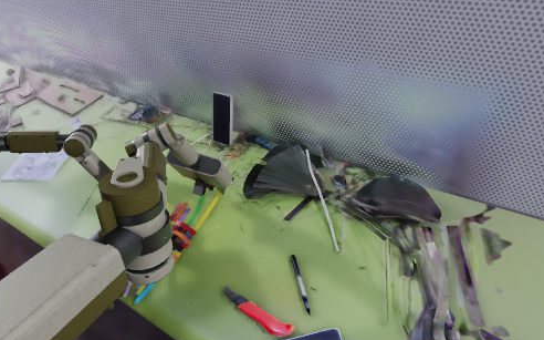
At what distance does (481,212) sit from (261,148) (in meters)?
0.64

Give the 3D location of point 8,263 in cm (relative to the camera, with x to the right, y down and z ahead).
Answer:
(-143.6, 50.6, 217.1)

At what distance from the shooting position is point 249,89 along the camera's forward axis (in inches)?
46.13

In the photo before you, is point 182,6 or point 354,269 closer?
point 354,269

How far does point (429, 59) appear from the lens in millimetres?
800

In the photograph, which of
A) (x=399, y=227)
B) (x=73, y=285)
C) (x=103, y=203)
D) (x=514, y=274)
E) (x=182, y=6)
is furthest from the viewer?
(x=182, y=6)

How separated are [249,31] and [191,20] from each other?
0.657 ft

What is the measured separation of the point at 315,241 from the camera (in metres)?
0.97

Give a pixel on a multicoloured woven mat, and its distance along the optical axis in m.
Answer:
(182, 244), 1.038 m

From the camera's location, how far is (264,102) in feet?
3.84

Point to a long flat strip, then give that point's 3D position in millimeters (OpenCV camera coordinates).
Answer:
[469, 294], at (402, 252, 803)

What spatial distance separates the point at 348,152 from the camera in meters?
1.11

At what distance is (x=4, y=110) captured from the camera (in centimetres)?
176.5

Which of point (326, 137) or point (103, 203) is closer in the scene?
point (103, 203)

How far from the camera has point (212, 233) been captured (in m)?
1.05

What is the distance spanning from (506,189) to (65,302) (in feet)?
2.96

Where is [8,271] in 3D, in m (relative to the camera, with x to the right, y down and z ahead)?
(-1.204, 0.465, 1.820)

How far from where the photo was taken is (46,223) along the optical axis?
119.6cm

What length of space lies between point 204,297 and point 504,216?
0.73 meters
